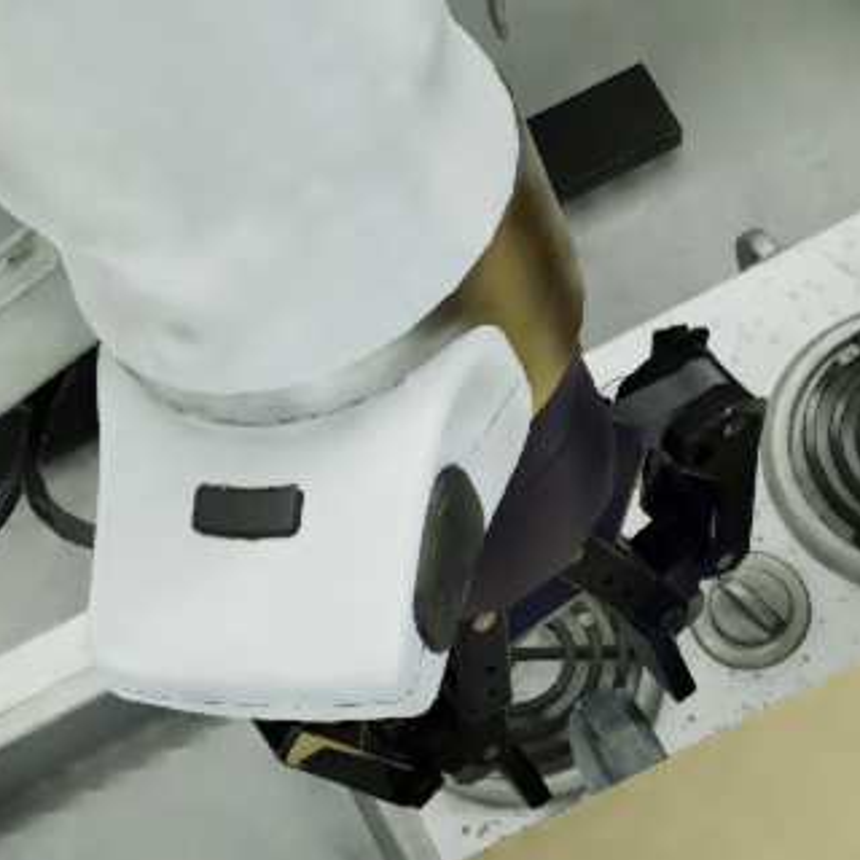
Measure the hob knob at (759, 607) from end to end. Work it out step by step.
Real size ≈ 3.6 cm
Edge pixels: (709, 607), (792, 607)
Size in the image = 792 - 709 = 83 px
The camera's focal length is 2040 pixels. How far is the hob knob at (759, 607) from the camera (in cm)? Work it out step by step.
Distance from the camera = focal length · real size / size in the image = 2040 · 3.6 / 83 = 88.5 cm
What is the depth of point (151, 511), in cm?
36.9
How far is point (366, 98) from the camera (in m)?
0.311
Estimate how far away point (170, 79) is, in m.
0.292
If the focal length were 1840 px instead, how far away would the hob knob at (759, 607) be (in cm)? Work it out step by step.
Distance from the camera = focal length · real size / size in the image = 1840 · 3.6 / 83 = 79.8 cm
